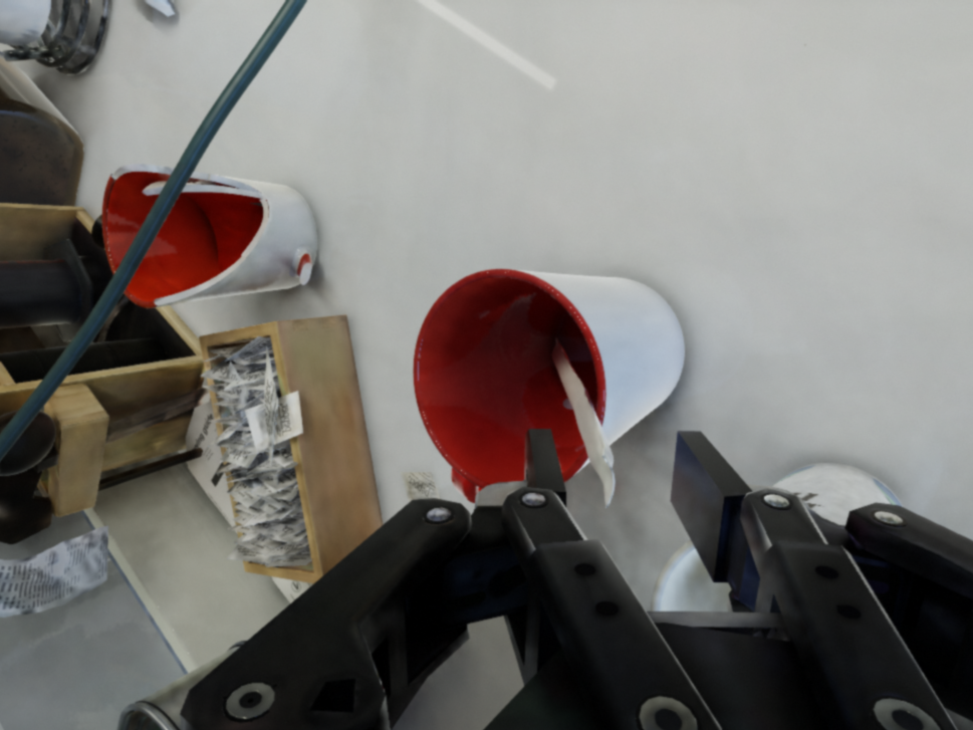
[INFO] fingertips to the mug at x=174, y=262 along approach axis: 28.9 cm
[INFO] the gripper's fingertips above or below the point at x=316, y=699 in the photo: above
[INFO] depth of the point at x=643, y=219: 31.3 cm
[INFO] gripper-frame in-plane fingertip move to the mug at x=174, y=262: left by 25.4 cm and up by 2.0 cm
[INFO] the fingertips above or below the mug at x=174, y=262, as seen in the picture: below
